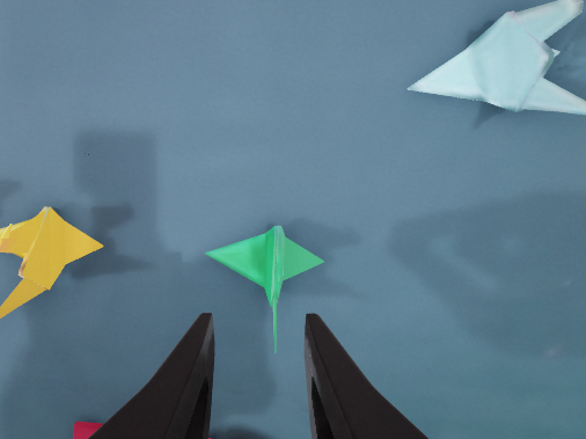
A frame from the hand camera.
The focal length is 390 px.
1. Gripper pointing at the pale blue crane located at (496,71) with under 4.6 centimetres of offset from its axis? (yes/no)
No.
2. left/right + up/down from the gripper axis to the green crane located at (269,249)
Right 0.5 centimetres, down 1.9 centimetres.
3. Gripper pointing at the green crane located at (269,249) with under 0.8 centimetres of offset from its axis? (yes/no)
No.
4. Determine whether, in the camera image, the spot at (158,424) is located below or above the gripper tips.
Below.
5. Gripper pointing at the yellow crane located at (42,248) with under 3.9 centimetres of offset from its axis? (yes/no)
No.
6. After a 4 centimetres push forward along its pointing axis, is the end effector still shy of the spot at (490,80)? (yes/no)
Yes.
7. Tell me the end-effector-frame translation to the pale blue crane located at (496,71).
Right 9.2 centimetres, up 5.5 centimetres, forward 8.1 centimetres.
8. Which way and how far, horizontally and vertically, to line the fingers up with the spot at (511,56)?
Right 9.5 centimetres, up 6.1 centimetres.
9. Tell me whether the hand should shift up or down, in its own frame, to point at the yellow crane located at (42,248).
Down.
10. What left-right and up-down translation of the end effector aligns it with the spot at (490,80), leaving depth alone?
Right 9.1 centimetres, up 5.1 centimetres.
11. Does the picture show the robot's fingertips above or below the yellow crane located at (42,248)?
Below.
